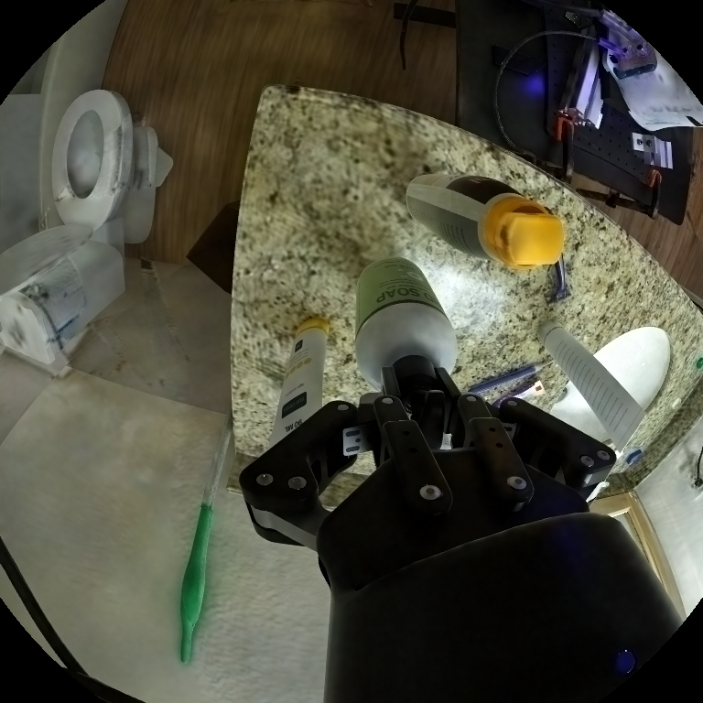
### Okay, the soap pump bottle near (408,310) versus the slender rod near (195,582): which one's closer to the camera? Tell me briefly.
The soap pump bottle.

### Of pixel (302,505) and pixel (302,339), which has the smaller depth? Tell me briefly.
That's pixel (302,505).

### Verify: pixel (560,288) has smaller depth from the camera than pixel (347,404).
No

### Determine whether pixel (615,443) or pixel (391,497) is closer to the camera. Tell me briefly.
Pixel (391,497), I think.

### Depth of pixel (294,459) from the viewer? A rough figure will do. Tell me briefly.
That's 9 centimeters.

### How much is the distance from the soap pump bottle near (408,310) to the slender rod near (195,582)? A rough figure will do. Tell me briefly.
Looks like 42 centimeters.

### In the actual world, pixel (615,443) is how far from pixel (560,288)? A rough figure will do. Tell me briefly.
~19 centimeters

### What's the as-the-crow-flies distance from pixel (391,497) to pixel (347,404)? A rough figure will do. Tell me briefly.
5 centimeters or so.

